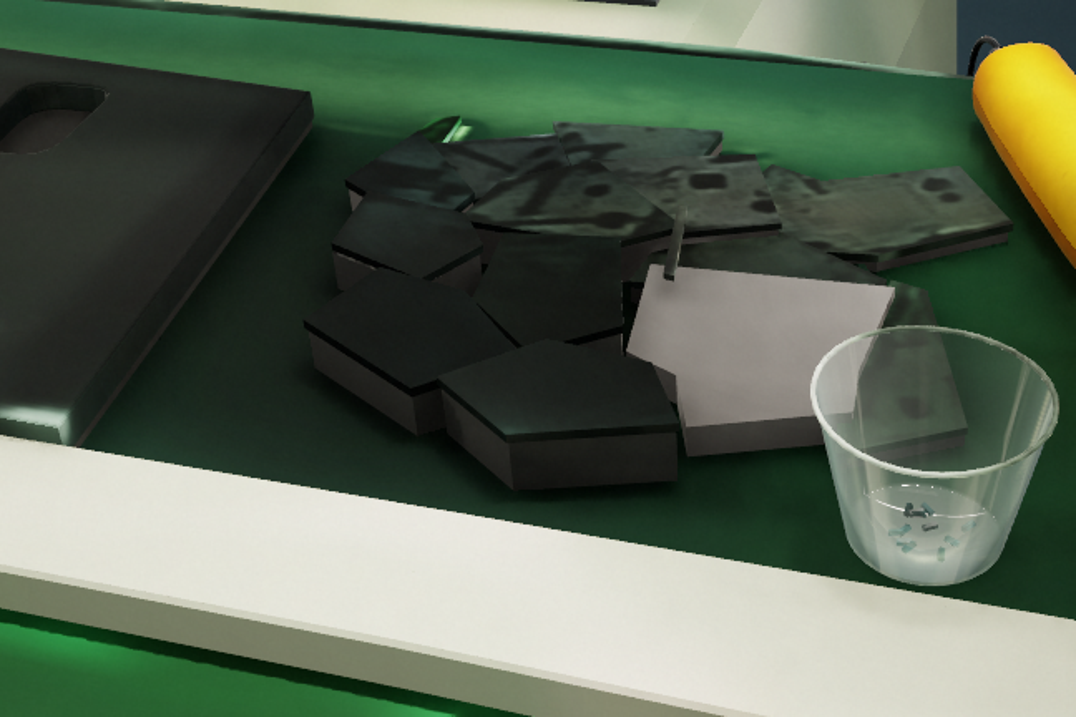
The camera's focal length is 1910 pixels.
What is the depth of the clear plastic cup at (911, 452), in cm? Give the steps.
True size ~ 6.9 cm
Edge pixels: (865, 562), (964, 330)
Apparent size = sqrt((964 - 865)**2 + (562 - 330)**2) = 252 px
Distance = focal length * true size / apparent size = 1910 * 6.9 / 252 = 52.3 cm
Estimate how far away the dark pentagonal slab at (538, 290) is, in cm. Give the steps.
True size ~ 4.7 cm
Edge pixels: (476, 290), (622, 290)
Apparent size = 622 - 476 = 146 px
Distance = focal length * true size / apparent size = 1910 * 4.7 / 146 = 61.5 cm
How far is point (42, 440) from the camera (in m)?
0.593
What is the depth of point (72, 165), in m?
0.716
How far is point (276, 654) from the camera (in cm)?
52.7
